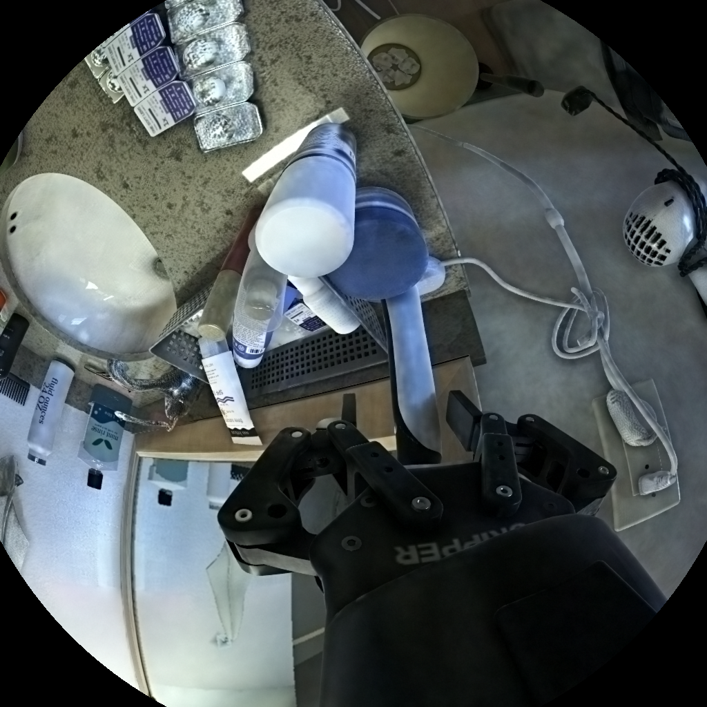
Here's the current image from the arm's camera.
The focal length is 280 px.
| estimated depth of the white hair dryer near (646, 245) | 0.141 meters |
| estimated depth of the gray organizer basket near (288, 335) | 0.333 meters |
| estimated depth of the mouthwash bottle near (92, 449) | 0.422 meters |
